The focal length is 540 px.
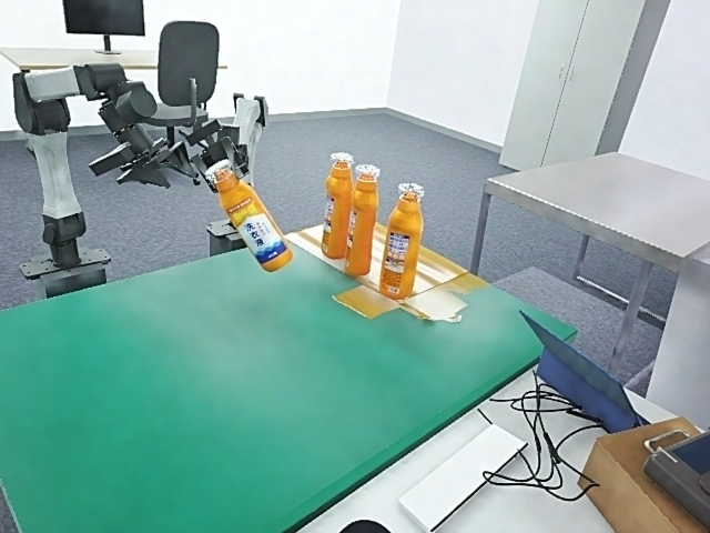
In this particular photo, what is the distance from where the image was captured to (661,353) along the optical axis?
6.498ft

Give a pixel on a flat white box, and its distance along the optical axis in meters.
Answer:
(452, 489), 0.881 meters

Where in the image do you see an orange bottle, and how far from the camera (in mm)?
(262, 229), 1293 mm

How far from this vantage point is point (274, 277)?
142.3 cm

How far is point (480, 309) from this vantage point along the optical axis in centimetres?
139.8

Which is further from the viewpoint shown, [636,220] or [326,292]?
[636,220]

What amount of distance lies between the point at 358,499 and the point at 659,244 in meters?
1.484

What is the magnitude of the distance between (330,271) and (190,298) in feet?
1.268

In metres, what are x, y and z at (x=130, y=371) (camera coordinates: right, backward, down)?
(-0.435, -1.039, 0.203)

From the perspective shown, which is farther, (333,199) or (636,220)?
(636,220)

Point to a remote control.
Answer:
(676, 462)

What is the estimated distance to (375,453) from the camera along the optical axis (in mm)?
927

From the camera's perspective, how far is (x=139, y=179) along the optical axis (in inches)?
44.47

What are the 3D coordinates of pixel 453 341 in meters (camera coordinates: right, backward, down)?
(0.230, -1.254, 0.175)

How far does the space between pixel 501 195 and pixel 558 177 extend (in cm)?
37.5

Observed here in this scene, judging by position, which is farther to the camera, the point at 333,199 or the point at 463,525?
the point at 333,199

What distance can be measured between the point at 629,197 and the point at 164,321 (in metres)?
1.970

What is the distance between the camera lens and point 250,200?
1259mm

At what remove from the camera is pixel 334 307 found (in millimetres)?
1327

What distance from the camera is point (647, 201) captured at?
225.2cm
